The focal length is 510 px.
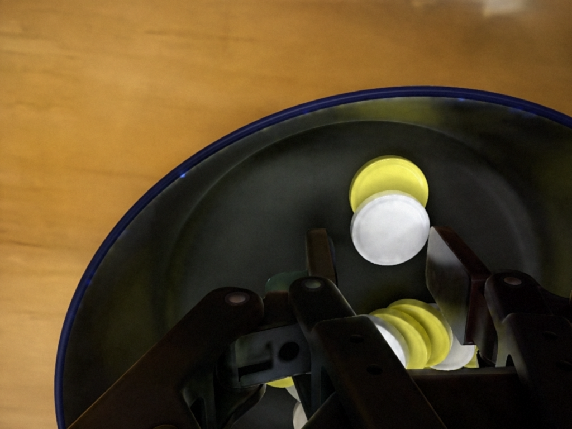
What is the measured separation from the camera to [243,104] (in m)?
0.170

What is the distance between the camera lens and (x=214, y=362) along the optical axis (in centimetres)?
10.4

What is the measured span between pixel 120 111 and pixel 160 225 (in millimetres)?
48

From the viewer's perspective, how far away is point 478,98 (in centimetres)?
10.5

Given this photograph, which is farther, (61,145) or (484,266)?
(61,145)

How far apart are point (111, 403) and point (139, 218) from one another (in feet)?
0.147

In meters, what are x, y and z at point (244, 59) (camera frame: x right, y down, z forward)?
(-0.013, -0.050, 0.165)

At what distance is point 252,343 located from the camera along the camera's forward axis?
117mm

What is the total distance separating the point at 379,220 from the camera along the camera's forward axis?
171 mm

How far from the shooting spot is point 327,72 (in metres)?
0.167

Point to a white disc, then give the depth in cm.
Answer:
(398, 218), 17.2 cm

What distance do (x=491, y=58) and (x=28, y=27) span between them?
5.80 inches

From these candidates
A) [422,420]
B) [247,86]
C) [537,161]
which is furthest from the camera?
[247,86]

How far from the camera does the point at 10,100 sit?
0.167m

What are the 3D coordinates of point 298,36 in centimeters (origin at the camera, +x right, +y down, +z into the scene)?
(0.4, -5.6, 16.3)

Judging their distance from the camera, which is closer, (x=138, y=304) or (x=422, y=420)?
(x=422, y=420)

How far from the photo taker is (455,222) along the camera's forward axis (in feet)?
0.594
